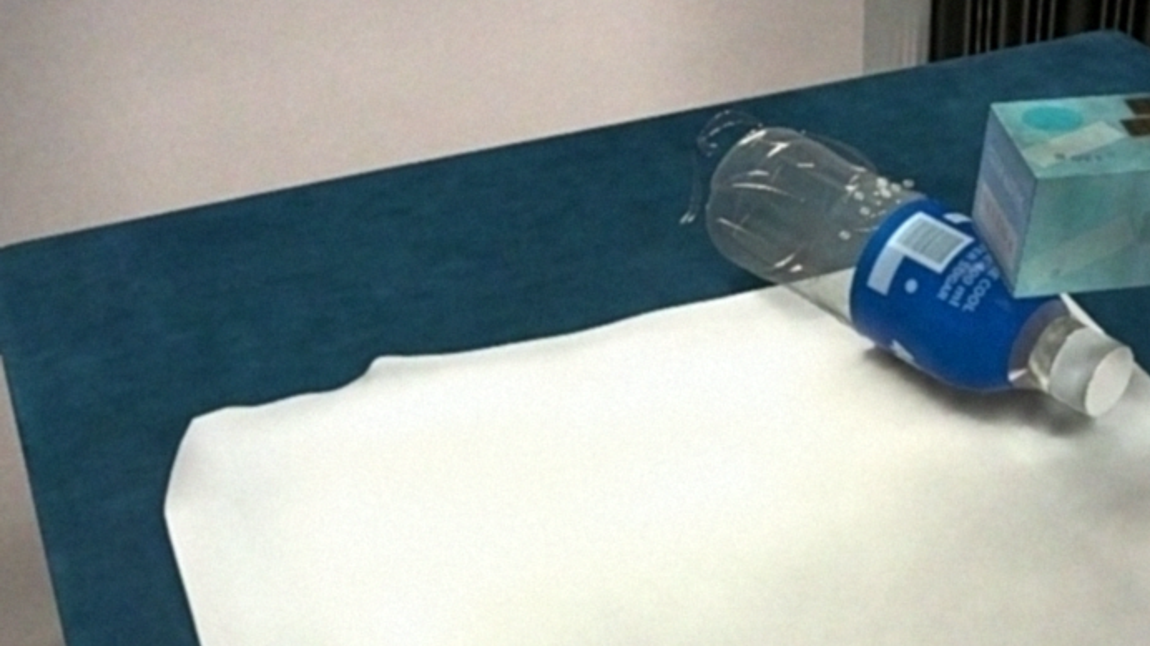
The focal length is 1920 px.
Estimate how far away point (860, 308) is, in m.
0.787
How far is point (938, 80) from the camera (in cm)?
101.4
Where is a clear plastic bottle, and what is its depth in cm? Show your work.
Position in the image: (850, 211)
Edge pixels: (841, 323), (918, 189)
Size in the image = sqrt((918 - 841)^2 + (323 - 189)^2) = 155 px
Real size ≈ 6.4 cm
Depth = focal length * real size / size in the image = 1920 * 6.4 / 155 = 79.3 cm
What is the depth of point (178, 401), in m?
0.783
